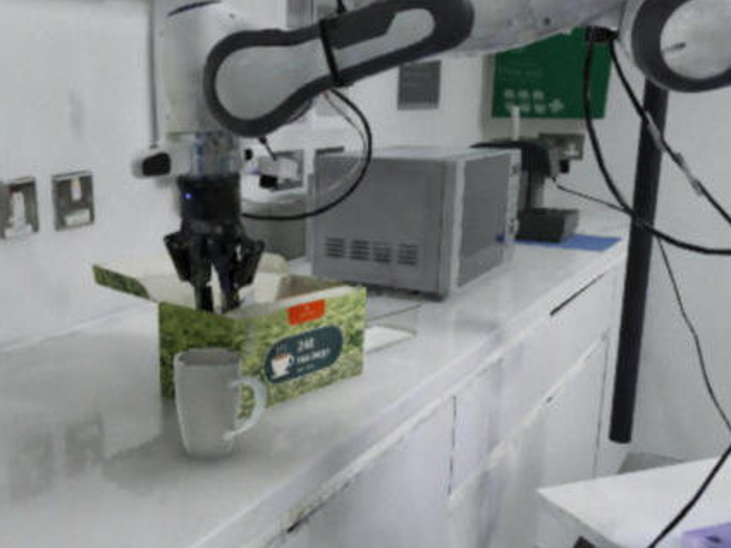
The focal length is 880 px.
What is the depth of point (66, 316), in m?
1.396
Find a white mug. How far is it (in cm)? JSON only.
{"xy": [215, 418], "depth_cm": 89.3}
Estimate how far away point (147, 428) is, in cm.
99.4
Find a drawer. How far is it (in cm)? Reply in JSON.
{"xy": [477, 411], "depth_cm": 138.1}
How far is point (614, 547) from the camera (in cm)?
103.4
